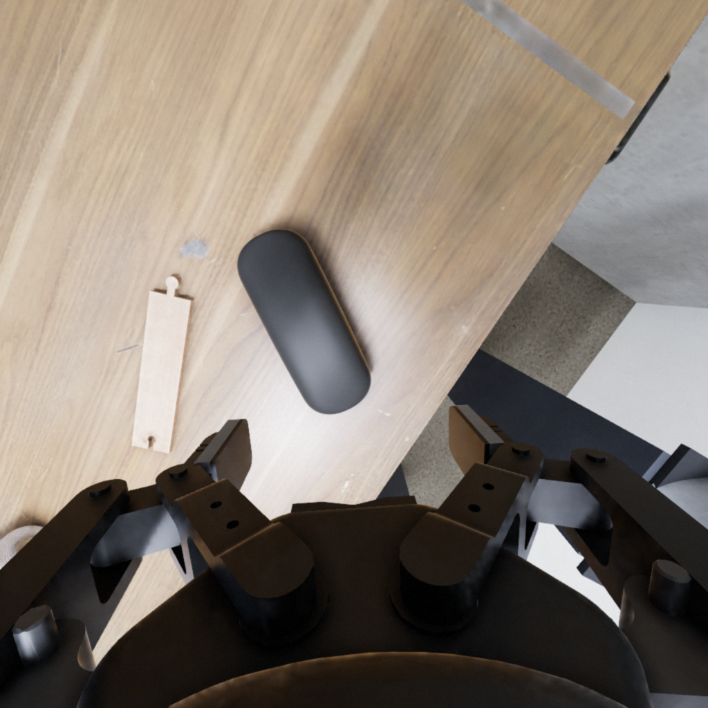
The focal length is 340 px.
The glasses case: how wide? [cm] 6.2 cm
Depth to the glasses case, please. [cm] 26.7 cm
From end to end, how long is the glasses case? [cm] 15.9 cm
